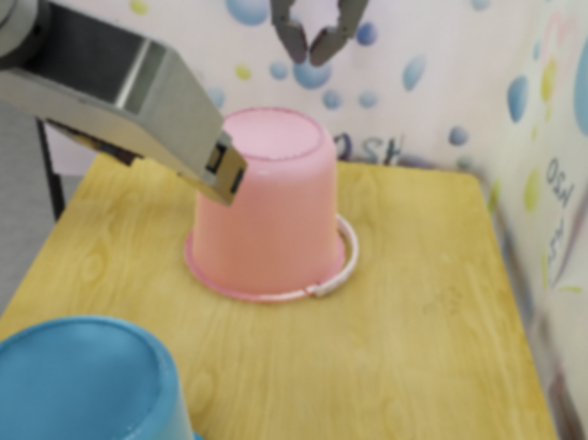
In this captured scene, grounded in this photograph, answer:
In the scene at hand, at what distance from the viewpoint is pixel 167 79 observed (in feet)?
1.035

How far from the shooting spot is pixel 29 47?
0.304 m

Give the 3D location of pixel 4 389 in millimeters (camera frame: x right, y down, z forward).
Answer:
(-201, 118, 483)

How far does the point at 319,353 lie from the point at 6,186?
188.2 centimetres

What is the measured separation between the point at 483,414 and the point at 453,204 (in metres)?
0.397

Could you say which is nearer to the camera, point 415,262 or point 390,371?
point 390,371

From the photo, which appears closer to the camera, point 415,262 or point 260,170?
point 260,170

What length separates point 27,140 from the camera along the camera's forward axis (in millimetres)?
2603

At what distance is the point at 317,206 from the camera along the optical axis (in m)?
0.792

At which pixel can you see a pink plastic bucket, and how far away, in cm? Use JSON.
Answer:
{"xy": [252, 256], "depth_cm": 79.9}

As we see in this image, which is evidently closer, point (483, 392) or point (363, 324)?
point (483, 392)

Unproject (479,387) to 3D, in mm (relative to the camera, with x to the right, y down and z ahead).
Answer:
(202, 181, 727)

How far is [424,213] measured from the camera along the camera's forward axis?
998mm

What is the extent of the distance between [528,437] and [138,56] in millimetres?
560

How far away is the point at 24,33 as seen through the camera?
0.296m

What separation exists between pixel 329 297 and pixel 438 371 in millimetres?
163

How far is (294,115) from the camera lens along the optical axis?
84.8 cm

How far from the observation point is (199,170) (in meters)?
0.407
